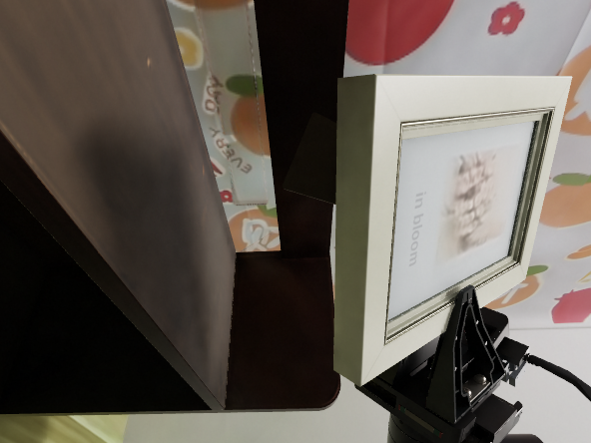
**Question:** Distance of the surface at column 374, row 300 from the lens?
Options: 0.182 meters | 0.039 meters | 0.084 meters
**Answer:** 0.182 meters

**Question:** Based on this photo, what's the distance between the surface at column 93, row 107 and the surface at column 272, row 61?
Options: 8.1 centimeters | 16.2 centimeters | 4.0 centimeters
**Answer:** 16.2 centimeters

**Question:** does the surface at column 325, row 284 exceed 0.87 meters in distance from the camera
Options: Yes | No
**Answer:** No

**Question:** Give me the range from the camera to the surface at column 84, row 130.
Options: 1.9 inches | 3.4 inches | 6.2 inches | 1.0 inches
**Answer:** 6.2 inches

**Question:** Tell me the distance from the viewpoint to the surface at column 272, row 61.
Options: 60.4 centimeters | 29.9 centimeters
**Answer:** 29.9 centimeters

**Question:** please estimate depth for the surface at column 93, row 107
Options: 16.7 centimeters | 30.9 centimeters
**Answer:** 16.7 centimeters

